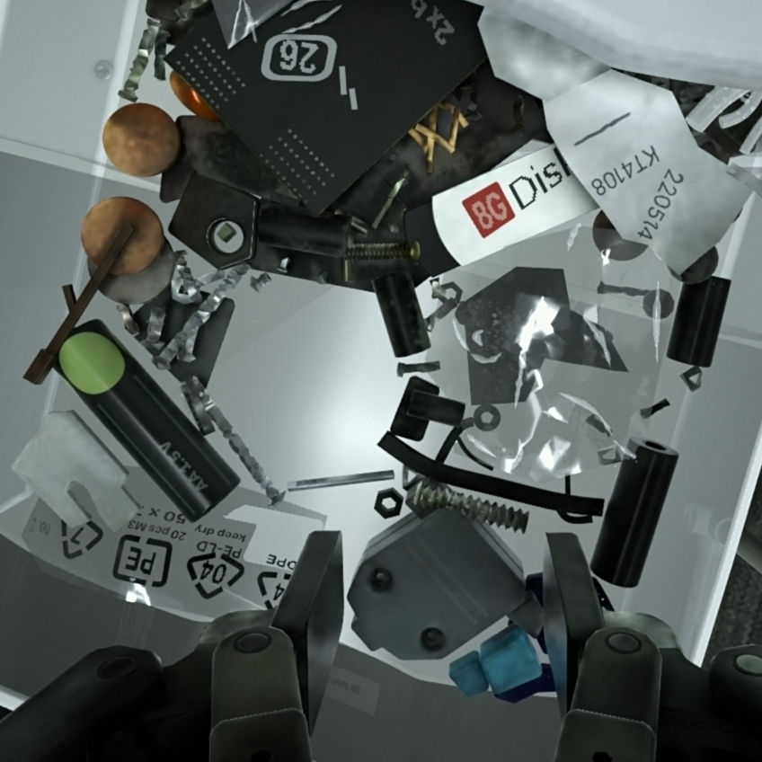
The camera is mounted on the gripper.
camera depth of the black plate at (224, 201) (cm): 17.6
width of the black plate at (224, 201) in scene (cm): 1.9
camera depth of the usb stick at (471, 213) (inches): 6.7
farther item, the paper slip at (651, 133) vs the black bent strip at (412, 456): black bent strip
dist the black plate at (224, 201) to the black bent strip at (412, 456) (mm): 71
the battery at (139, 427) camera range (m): 0.170
